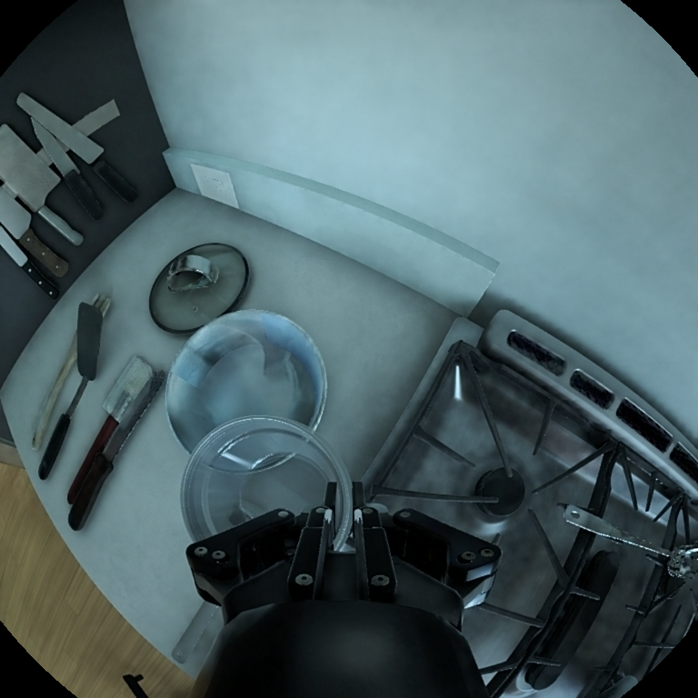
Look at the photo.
(1) Between the dark handled utensil at pixel column 134, row 412 and the glass pot lid at pixel column 209, row 286, what's closest to the camera?
Solution: dark handled utensil
(2) Between the spot at column 383, row 15 and the knife at pixel column 83, row 188, what's closest to the camera?
Solution: spot at column 383, row 15
(3) Between the spot at column 26, row 250 and the spot at column 648, row 327, what's closest to the camera?
Solution: spot at column 648, row 327
